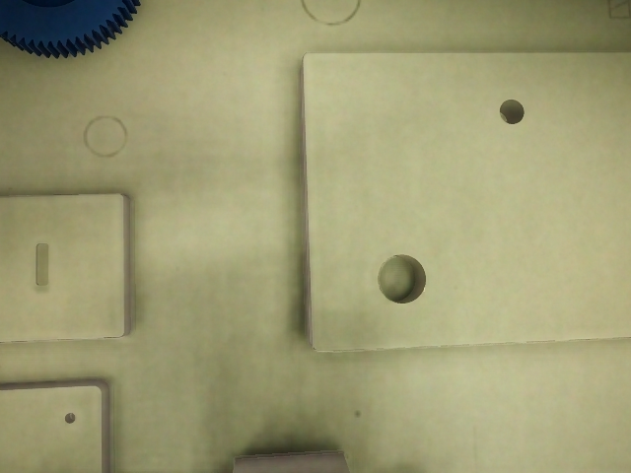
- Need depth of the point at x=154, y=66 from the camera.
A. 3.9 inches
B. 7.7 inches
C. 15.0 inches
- B. 7.7 inches
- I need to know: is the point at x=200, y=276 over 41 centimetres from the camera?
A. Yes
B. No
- B. No
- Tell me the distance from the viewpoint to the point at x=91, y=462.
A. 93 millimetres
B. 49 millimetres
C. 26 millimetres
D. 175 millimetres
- D. 175 millimetres
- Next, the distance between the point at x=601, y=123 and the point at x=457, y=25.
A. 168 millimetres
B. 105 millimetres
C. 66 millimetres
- C. 66 millimetres
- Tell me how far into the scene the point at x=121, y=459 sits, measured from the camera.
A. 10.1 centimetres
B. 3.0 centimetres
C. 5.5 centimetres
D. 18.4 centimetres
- D. 18.4 centimetres
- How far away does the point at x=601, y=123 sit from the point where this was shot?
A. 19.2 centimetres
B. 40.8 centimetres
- A. 19.2 centimetres
